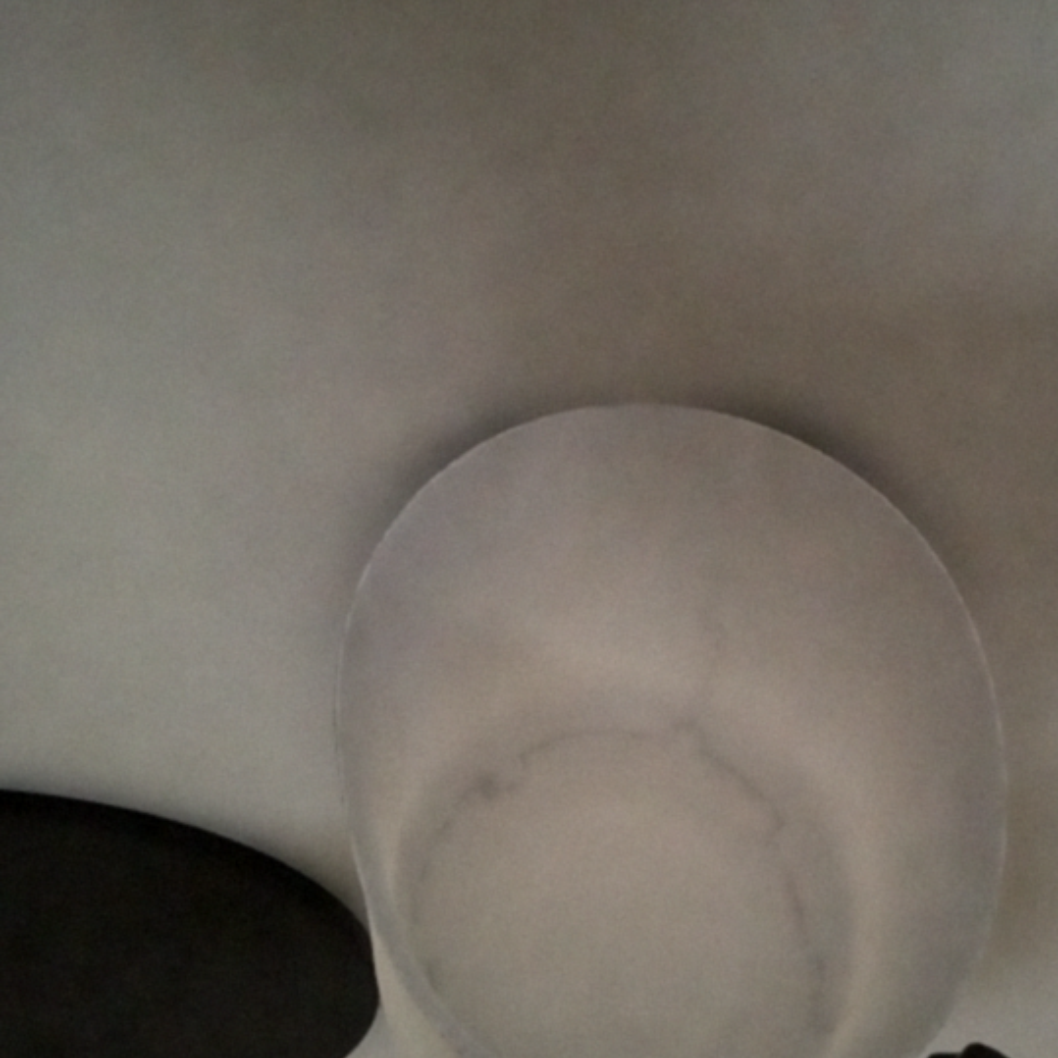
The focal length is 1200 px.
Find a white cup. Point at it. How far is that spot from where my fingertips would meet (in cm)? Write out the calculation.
Where the fingertips would meet: at (759, 1057), depth: about 10.3 cm
White cup: at (633, 697), depth: about 15.2 cm
Forward = object depth - fingertip depth = 15.2 - 10.3 = 4.9 cm
Right of the fingertips: about -1.1 cm
Down from the fingertips: about -2.3 cm
Distance = sqrt(forward^2 + right^2 + down^2) = sqrt(4.9^2 + (-1.1)^2 + (-2.3)^2) = 5.5 cm
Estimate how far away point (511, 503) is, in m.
0.12
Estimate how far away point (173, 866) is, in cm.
16.6
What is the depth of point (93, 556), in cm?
12.8
